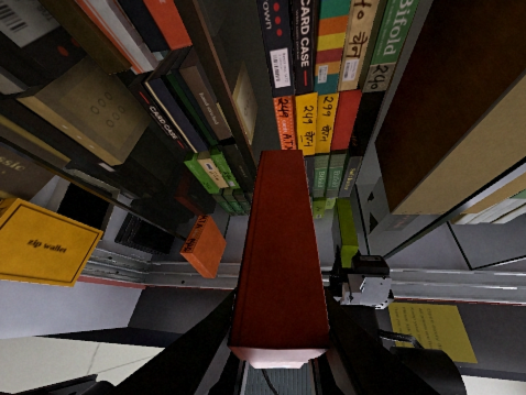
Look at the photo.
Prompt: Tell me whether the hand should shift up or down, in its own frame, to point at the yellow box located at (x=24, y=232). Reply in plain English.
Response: For pointing at the yellow box located at (x=24, y=232), the required vertical shift in the gripper's frame is down.

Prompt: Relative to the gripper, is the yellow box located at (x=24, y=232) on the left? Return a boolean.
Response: true

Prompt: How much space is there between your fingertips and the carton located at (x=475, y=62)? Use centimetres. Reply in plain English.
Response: The straight-line distance between the gripper tips and the carton located at (x=475, y=62) is 27.0 cm.

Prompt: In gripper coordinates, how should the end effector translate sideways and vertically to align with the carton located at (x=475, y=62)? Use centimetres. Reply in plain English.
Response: In the gripper's frame, pointing the fingers straight at the carton located at (x=475, y=62) calls for a shift of 18.3 cm to the right and 13.4 cm up.

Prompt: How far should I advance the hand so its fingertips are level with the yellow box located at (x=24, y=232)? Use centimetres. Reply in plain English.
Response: Projected onto the approach axis, the distance from the fingertips to the yellow box located at (x=24, y=232) comes to 16.5 cm.

